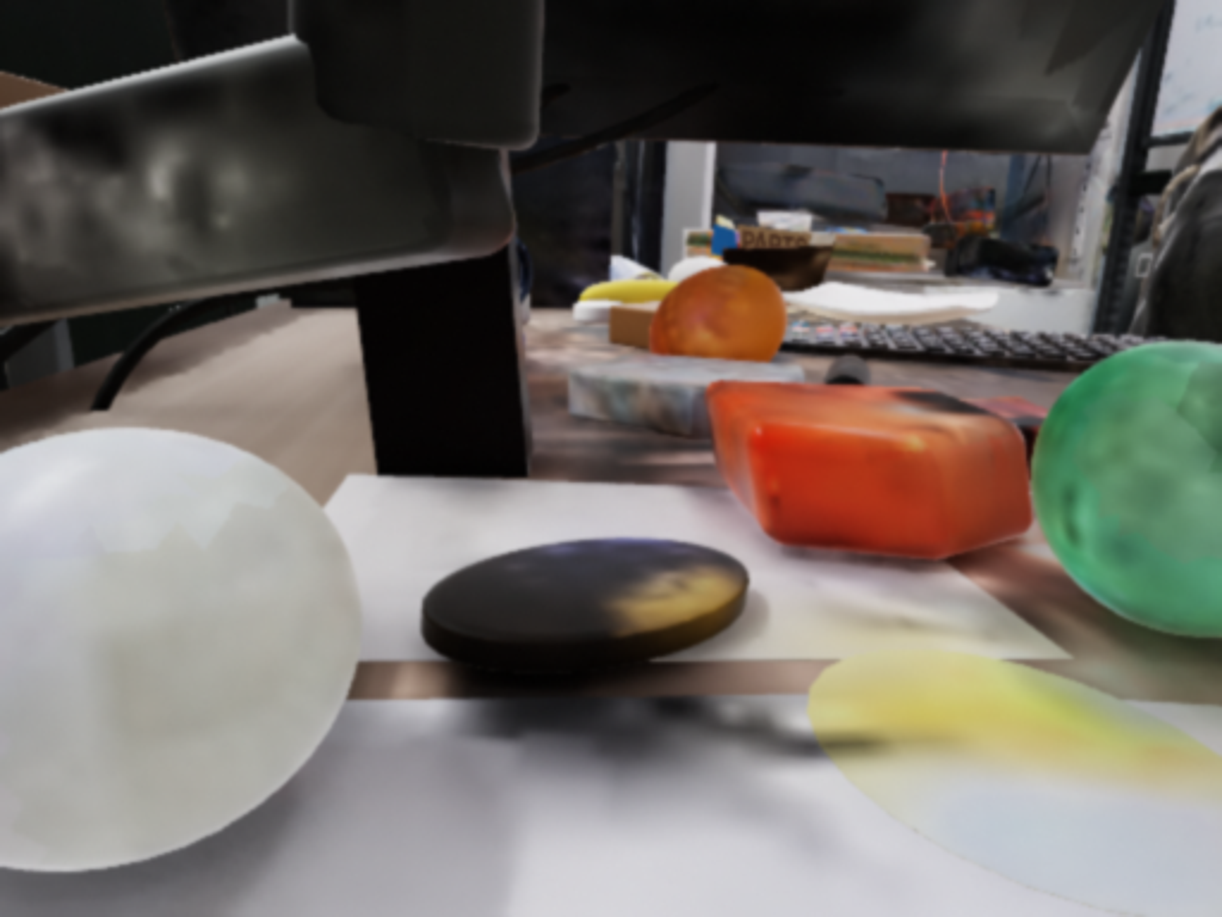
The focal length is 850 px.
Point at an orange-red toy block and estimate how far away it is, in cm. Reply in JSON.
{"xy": [886, 474], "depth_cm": 23.6}
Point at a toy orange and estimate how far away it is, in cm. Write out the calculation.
Position in the image: (729, 323)
Edges: (659, 307), (787, 316)
Apparent size = √((787 − 659)² + (316 − 307)²) = 128 px
Real size ≈ 7.0 cm
Distance from the camera = focal length × real size / apparent size = 850 × 7.0 / 128 = 46.5 cm
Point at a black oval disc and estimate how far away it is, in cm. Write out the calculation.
Position in the image: (674, 612)
Edges: (420, 620), (749, 590)
Apparent size = √((749 − 420)² + (620 − 590)²) = 330 px
Real size ≈ 7.7 cm
Distance from the camera = focal length × real size / apparent size = 850 × 7.7 / 330 = 19.8 cm
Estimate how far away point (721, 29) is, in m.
0.487
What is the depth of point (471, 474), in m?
0.317
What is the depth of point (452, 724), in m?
0.162
